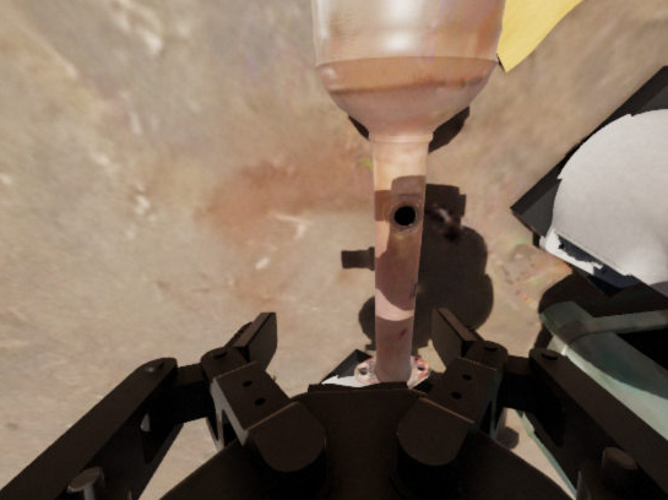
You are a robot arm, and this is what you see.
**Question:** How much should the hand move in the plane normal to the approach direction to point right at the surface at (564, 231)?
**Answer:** In the gripper's frame, pointing the fingers straight at the surface at (564, 231) calls for a shift of 8.7 in to the right and 1.6 in up.

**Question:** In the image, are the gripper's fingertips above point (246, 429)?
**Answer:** Yes.

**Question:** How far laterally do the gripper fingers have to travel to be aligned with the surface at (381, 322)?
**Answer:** Roughly 1.2 in to the right for the surface at (381, 322).

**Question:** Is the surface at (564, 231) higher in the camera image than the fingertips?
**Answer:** Yes.

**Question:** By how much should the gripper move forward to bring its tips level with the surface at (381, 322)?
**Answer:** About 4.7 in.

